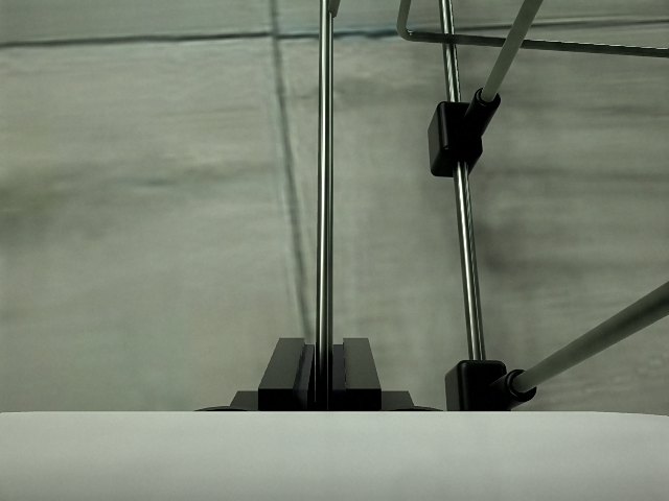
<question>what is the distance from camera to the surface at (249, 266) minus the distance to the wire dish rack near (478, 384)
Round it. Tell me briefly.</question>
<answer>5 centimetres more distance.</answer>
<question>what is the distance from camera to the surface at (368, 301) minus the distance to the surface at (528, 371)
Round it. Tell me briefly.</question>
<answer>6 centimetres more distance.</answer>
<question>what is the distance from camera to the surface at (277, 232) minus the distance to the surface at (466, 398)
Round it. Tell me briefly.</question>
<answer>5 centimetres more distance.</answer>
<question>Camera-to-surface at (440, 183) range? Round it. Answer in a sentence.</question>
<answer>That's 20 centimetres.</answer>
